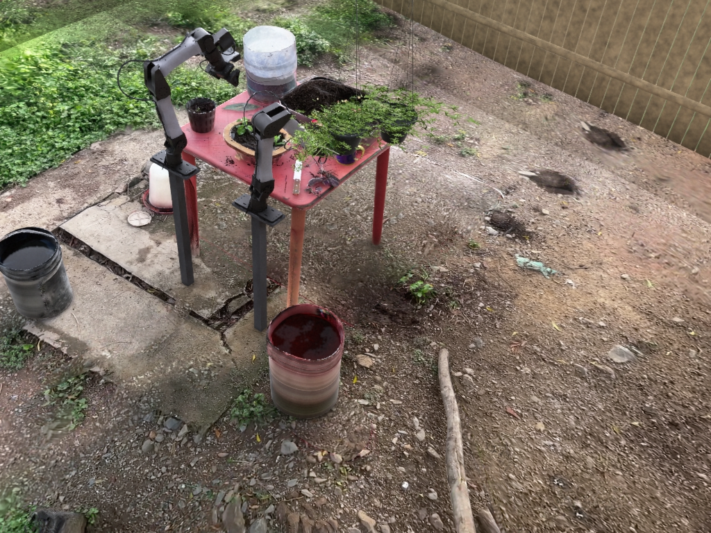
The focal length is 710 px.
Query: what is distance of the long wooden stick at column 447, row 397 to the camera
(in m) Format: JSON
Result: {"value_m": 2.91}
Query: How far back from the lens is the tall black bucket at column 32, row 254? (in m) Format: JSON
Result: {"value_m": 3.18}
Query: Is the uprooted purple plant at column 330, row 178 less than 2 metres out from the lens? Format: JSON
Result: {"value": false}
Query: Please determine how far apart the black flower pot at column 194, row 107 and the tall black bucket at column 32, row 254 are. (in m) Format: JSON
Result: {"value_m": 0.98}
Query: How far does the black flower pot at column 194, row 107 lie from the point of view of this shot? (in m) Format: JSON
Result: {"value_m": 3.18}
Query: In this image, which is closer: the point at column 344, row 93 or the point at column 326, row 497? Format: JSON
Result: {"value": "point at column 326, row 497"}
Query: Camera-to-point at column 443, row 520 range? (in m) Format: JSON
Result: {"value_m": 2.67}
